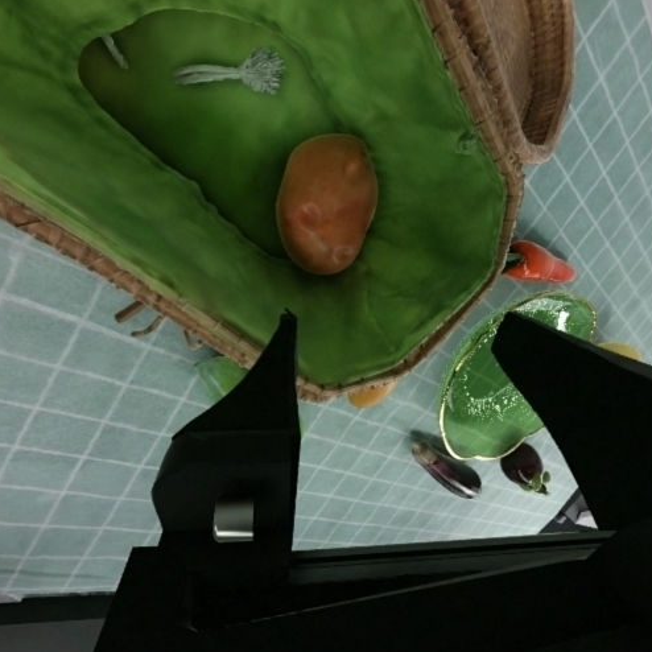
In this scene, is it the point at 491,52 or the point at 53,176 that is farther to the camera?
the point at 491,52

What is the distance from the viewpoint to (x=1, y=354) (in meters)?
0.198

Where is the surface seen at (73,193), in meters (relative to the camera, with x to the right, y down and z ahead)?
(-0.091, -0.049, 0.095)

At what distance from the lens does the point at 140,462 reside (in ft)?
0.932

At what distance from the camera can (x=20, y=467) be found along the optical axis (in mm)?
244

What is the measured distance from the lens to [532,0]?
204mm

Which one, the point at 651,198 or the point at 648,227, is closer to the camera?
the point at 651,198

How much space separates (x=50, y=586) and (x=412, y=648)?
444 millimetres

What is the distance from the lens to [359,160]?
16.5 cm

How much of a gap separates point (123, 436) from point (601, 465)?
0.312 metres

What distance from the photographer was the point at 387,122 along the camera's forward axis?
0.531ft

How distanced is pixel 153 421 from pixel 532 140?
1.264 ft

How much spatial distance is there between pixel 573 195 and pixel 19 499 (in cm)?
61.8

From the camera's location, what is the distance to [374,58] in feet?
0.413

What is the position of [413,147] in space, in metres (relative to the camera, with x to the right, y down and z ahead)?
(0.051, -0.110, 0.167)

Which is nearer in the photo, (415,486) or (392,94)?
(392,94)

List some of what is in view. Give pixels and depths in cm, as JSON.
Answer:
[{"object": "reddish-brown potato", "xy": [330, 206], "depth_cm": 16.8}, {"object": "purple eggplant", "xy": [450, 479], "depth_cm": 43.6}, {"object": "dark purple mangosteen", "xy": [518, 461], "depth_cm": 50.4}, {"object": "red carrot", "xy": [532, 259], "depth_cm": 30.1}]

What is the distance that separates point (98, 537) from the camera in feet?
1.007
